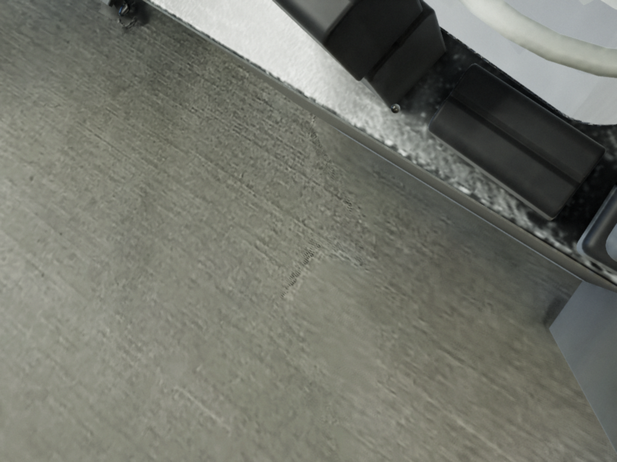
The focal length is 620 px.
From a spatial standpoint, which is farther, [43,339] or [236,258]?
[43,339]

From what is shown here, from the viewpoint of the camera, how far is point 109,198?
139.9cm

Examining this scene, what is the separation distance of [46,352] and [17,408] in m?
0.156

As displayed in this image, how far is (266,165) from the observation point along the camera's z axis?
1.283m

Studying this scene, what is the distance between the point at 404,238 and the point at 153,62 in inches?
26.84

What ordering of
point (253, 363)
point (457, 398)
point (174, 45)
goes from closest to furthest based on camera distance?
point (457, 398), point (253, 363), point (174, 45)

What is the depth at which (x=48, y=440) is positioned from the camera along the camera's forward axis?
1.425 meters

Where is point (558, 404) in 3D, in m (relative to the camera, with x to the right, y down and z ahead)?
(0.440, 0.305, 1.091)

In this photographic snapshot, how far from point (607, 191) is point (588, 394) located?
0.336m

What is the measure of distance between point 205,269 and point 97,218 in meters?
0.296

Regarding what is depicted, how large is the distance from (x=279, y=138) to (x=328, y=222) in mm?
203

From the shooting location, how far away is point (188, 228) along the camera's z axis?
133.4 centimetres

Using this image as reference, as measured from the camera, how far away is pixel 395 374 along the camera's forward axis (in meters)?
1.183

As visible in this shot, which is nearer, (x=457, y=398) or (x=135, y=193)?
(x=457, y=398)

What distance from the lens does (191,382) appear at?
4.320 feet

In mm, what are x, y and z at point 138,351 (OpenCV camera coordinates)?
(-371, 263, 1360)

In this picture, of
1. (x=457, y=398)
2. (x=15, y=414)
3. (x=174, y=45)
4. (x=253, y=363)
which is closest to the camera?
(x=457, y=398)

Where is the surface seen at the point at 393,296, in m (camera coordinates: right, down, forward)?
(0.163, 0.126, 1.190)

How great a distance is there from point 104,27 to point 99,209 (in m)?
0.417

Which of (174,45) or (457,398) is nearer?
(457,398)

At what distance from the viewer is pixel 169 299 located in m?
1.341

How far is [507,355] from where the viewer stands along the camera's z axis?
1.121 metres

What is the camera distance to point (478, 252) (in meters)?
1.144
